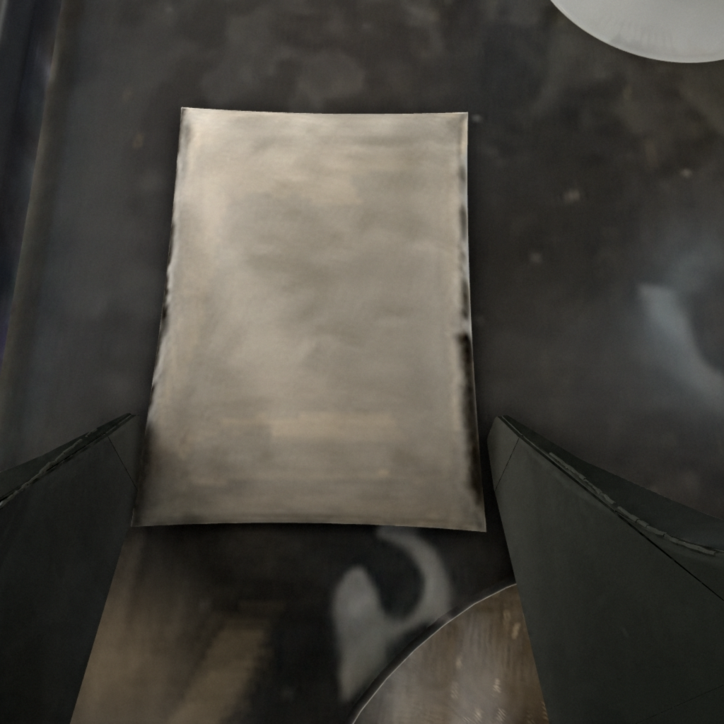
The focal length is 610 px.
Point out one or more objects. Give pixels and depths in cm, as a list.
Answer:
- flat rectangular sponge (301, 230): 16.0 cm

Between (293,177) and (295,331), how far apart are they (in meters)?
0.04

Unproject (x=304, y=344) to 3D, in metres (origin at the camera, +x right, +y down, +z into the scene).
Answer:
(-0.014, -0.004, 0.151)

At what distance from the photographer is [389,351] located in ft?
0.49

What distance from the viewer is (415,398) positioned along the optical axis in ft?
0.48

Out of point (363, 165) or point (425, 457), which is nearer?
point (425, 457)

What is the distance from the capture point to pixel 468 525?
0.475 feet

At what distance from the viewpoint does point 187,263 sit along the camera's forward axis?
158 millimetres

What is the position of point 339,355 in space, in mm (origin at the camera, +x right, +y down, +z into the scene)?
(-6, -1, 150)

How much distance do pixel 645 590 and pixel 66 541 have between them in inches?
3.81

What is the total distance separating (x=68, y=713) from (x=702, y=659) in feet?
0.36

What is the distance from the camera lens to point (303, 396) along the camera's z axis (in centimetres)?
14.7

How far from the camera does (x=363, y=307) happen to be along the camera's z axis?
154 mm

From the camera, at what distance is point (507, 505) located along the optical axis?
139 mm

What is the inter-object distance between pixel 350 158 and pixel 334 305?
44 mm

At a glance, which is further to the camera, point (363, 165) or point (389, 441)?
point (363, 165)

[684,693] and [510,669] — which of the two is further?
[510,669]

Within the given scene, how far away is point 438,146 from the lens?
169mm
